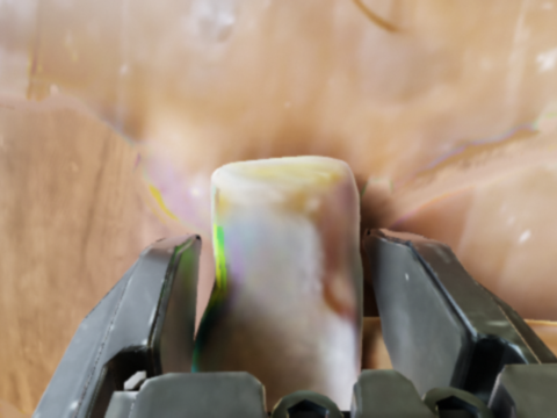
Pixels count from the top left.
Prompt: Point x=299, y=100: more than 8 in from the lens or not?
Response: no

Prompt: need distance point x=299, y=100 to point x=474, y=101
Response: 4.2 cm

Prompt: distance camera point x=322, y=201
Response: 8.2 cm

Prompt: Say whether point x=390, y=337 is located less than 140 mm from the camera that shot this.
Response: yes

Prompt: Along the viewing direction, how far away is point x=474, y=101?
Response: 10.4 cm

